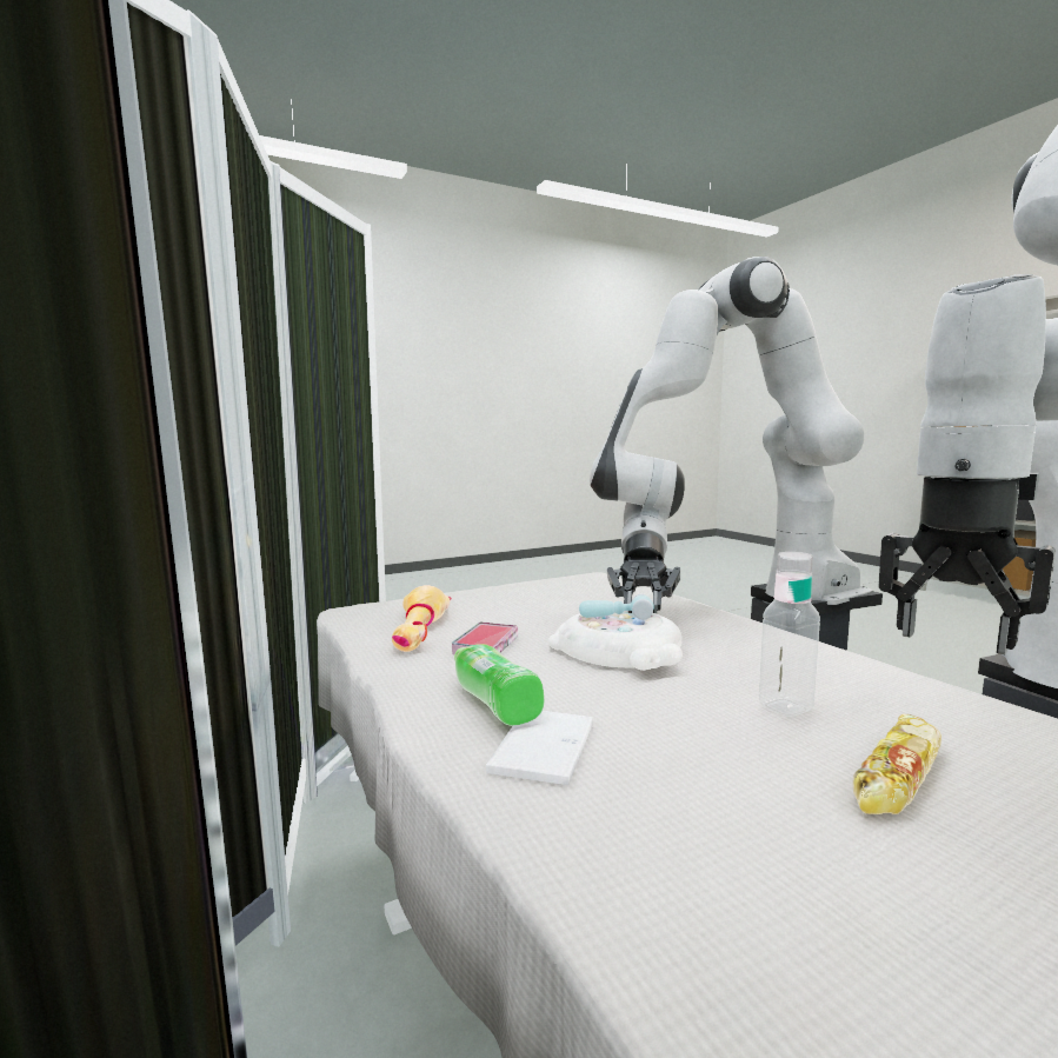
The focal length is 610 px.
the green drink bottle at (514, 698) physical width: 0.06 m
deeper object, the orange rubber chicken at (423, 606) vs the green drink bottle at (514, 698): the orange rubber chicken
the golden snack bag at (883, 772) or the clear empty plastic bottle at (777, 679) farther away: the clear empty plastic bottle
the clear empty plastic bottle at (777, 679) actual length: 0.18 m
